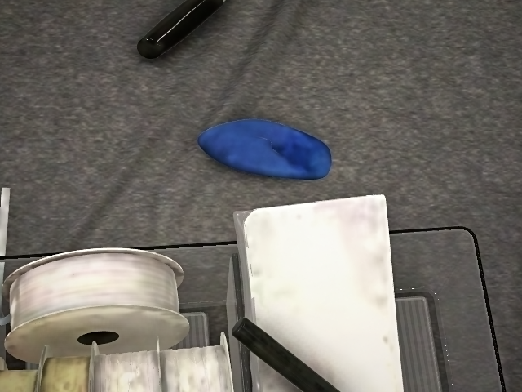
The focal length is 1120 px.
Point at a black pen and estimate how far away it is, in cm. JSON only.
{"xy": [252, 342], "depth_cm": 47.0}
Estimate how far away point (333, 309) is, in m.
0.495
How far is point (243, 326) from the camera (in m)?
0.469
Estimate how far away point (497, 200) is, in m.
0.577
